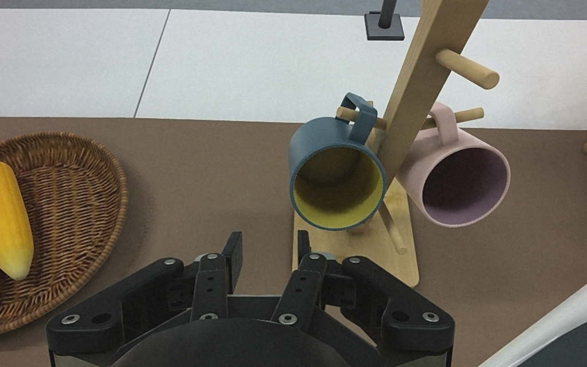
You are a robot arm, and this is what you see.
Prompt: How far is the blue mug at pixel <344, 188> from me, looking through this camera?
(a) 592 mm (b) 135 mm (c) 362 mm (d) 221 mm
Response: c

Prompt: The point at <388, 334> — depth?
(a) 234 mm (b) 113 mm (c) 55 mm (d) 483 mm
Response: b

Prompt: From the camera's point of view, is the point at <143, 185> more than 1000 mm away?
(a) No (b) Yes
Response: a

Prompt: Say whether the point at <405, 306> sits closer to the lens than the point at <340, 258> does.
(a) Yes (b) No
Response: a

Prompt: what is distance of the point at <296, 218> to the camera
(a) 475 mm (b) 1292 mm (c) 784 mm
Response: a

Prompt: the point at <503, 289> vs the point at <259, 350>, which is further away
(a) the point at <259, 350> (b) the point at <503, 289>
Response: b

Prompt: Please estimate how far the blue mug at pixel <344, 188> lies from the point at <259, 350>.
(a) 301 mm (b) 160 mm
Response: a

